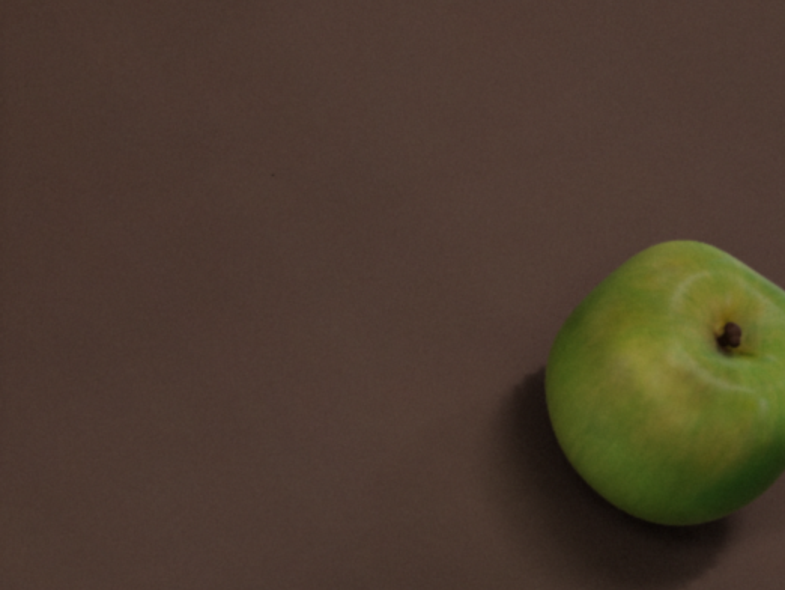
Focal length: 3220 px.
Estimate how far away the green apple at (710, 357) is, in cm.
97.5
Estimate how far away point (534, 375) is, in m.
1.008
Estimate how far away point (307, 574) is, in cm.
91.5
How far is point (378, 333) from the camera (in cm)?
98.6
